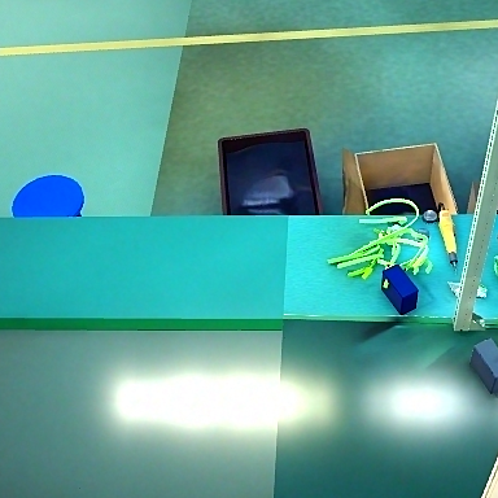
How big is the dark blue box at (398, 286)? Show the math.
Physical size ≈ 15.8 cm
Edges: (385, 269), (414, 308)
Apparent size = √((414 - 385)² + (308 - 269)²) = 49 px
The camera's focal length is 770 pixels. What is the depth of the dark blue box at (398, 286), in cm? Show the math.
Depth = focal length × physical size / apparent size = 770 × 15.8 / 49 = 248.3 cm
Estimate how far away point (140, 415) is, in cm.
236.8
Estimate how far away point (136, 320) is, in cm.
257.2
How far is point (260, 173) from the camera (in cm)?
346.1
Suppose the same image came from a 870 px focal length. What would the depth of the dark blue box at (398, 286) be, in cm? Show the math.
Depth = focal length × physical size / apparent size = 870 × 15.8 / 49 = 280.5 cm
